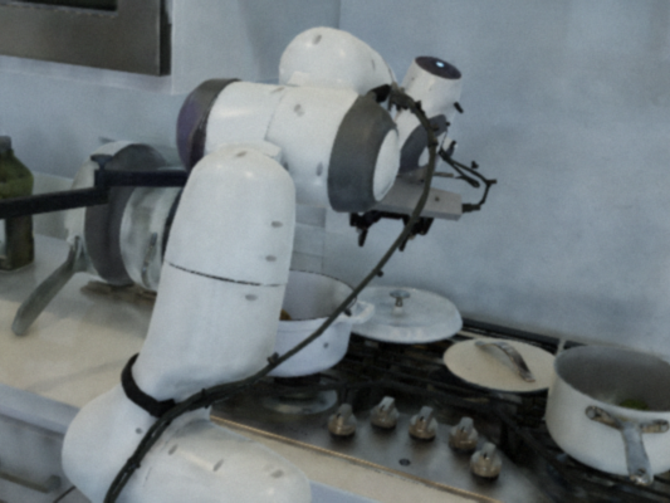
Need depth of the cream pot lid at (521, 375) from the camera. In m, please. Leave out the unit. 1.39
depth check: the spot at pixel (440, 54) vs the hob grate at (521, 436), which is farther spot at pixel (440, 54)
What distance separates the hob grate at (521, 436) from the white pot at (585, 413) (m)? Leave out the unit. 0.13
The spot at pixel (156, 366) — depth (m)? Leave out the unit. 0.73
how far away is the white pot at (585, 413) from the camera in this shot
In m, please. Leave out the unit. 1.13
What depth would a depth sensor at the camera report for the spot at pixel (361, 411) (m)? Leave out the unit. 1.34
